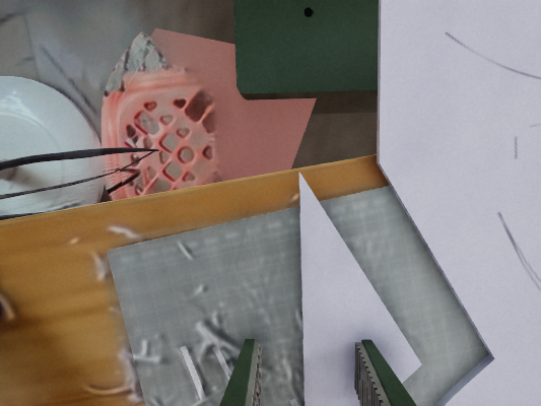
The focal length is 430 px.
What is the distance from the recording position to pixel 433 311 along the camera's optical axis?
20.1cm

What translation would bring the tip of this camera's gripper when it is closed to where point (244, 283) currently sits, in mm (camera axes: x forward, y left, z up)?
(3, 30, 37)

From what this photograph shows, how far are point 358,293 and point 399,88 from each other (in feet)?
0.305

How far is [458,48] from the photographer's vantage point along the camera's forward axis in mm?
185

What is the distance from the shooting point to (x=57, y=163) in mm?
848

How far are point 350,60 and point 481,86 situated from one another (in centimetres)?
39.4

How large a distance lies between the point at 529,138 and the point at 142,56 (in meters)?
0.535

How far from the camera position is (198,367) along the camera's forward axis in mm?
206

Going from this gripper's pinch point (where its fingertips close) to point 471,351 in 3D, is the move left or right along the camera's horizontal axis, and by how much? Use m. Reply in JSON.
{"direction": "right", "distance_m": 0.078}

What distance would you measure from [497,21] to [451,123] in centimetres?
4.7

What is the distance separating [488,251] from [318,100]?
0.486 metres

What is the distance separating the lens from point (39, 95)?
845 millimetres

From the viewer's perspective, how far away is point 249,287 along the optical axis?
0.663ft

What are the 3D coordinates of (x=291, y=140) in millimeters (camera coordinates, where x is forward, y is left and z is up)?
(623, -31, 90)

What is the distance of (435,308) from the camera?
0.201 meters

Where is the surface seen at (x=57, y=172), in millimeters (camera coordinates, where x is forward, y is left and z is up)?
(849, 412, 60)

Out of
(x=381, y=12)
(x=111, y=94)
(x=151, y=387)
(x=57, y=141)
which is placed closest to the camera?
(x=381, y=12)

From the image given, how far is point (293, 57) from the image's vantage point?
55.8cm

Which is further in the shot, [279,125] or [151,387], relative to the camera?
[279,125]

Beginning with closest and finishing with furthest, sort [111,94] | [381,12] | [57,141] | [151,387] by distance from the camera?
[381,12]
[151,387]
[111,94]
[57,141]

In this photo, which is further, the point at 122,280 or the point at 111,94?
the point at 111,94

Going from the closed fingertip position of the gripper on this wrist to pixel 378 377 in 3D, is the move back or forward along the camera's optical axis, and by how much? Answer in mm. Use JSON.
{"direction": "back", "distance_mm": 35}

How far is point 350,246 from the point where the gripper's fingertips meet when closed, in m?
0.058

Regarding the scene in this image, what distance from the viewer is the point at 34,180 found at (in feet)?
2.783

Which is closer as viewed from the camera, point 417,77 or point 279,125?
point 417,77

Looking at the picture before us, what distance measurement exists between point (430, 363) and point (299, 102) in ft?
1.543

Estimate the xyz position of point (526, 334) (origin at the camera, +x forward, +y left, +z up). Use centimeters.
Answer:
(19.6, -11.8, -6.0)
